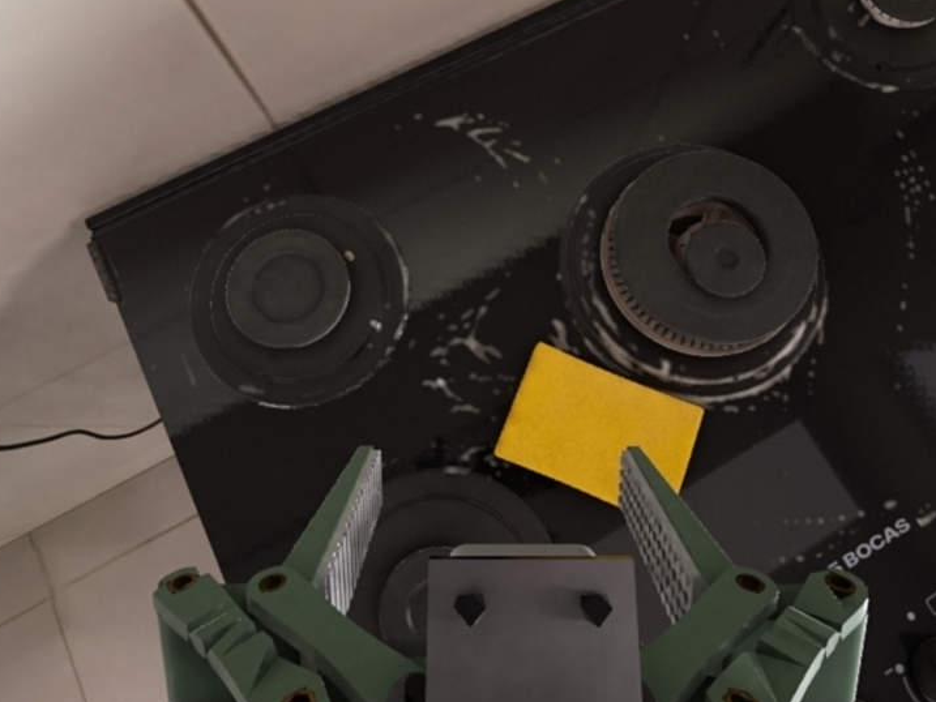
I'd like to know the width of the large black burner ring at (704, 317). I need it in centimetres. 13.9 centimetres
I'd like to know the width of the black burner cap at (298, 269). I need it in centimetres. 8.3 centimetres
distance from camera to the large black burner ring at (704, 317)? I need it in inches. 14.1 inches
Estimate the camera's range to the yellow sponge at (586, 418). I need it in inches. 14.0 inches
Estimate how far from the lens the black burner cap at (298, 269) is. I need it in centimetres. 37.2 centimetres
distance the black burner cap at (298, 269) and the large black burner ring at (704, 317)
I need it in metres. 0.276 metres
